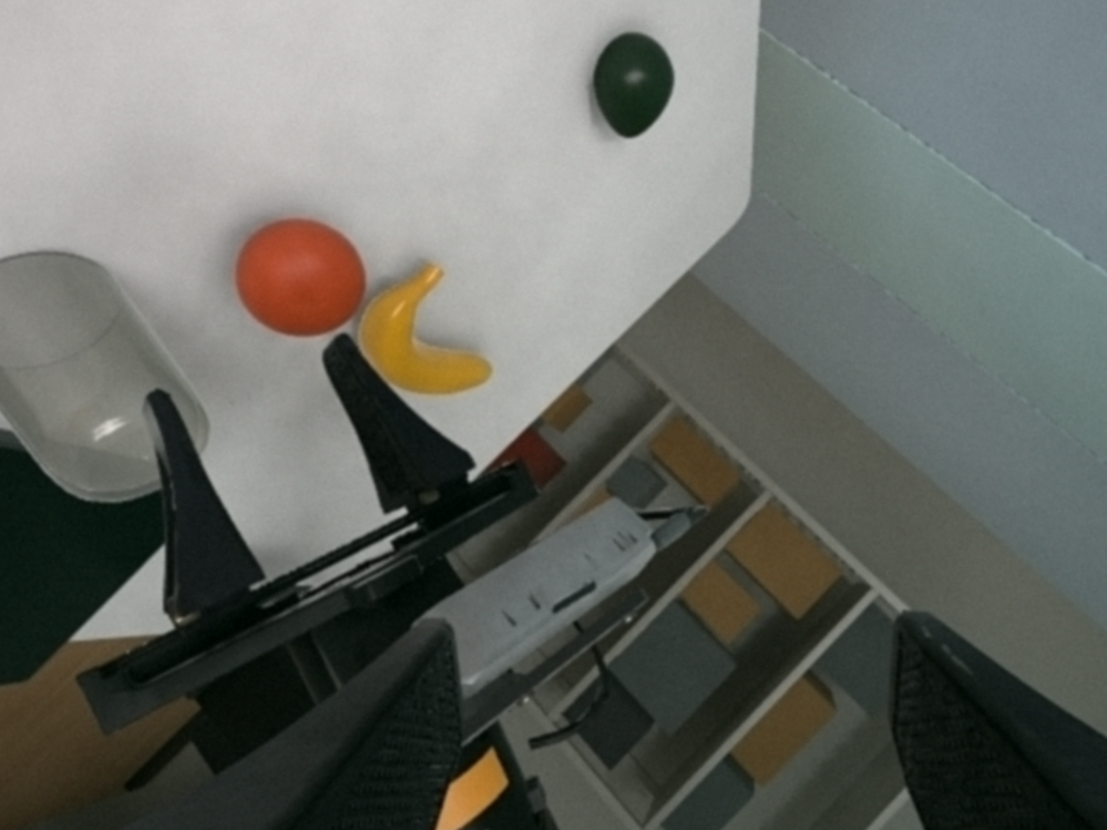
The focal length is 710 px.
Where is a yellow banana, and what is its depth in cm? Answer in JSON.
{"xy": [376, 338], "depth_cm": 47.8}
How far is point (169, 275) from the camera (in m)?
0.360
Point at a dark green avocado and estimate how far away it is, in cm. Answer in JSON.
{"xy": [641, 78], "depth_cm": 47.3}
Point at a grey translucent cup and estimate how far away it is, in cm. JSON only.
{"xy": [65, 306], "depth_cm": 29.3}
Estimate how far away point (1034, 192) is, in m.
0.670
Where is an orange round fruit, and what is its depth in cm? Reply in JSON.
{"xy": [294, 271], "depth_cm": 36.1}
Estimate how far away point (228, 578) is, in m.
0.216
